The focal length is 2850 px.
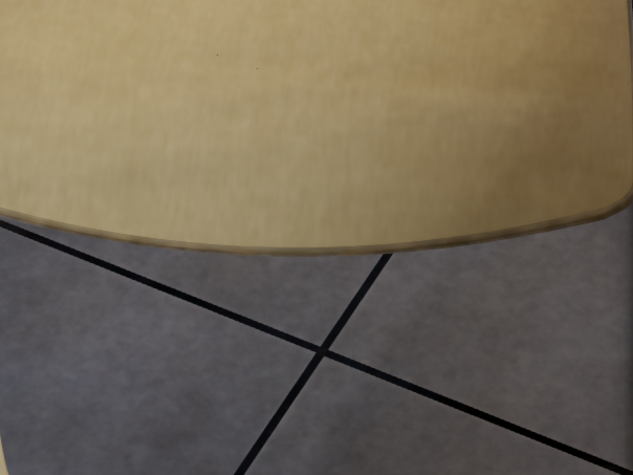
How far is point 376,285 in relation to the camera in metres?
1.949

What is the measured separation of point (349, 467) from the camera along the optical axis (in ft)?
6.054

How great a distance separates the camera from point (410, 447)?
185.6 centimetres

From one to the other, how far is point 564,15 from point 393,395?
472 millimetres

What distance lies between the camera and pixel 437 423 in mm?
1869

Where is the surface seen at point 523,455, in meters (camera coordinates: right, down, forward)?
(0.134, 0.141, 1.851)

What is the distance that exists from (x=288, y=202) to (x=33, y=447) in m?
0.512

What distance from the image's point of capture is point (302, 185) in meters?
1.402

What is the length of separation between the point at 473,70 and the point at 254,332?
1.704 ft

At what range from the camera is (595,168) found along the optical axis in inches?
54.91

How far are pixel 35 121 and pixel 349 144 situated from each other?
0.157 m

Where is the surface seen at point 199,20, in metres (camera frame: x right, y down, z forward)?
(-0.060, -0.112, 1.468)

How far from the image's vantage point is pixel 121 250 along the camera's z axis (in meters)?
1.972

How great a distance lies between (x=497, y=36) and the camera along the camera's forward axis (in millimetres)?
1460

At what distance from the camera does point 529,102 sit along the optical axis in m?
1.422

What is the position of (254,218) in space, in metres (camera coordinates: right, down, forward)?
(-0.031, -0.009, 1.397)
